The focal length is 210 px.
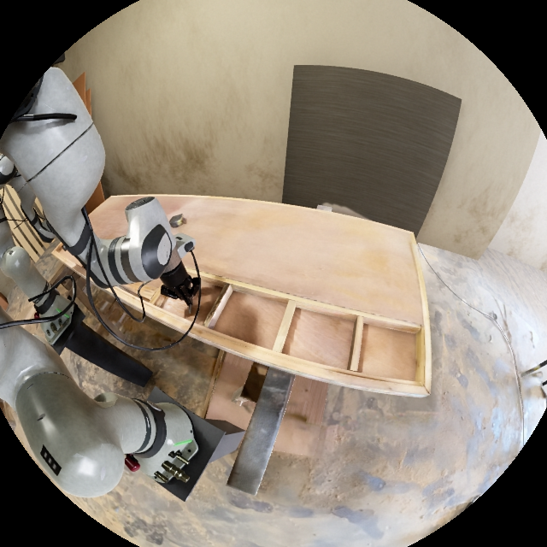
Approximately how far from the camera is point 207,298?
65.9cm

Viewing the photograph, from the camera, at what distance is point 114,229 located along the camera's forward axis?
925 millimetres

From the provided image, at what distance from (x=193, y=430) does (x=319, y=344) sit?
399 millimetres

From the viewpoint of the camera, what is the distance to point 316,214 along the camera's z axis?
0.871 metres

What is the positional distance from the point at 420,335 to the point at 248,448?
56.6cm

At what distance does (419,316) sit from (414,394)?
9.44 inches

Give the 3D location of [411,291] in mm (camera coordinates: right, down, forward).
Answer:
(457, 61, 589)

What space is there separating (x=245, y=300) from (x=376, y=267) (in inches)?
17.85

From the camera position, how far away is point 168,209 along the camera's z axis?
0.984 metres

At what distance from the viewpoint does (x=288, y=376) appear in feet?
1.645

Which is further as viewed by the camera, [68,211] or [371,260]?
[371,260]

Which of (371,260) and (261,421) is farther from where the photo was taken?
(371,260)

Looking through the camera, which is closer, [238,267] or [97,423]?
[97,423]

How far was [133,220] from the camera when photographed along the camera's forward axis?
0.324 meters

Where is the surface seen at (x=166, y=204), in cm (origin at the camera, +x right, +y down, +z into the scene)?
(-60.1, -38.5, 102.7)

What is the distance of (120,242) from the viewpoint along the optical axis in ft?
1.020

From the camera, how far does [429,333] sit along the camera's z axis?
0.490 m

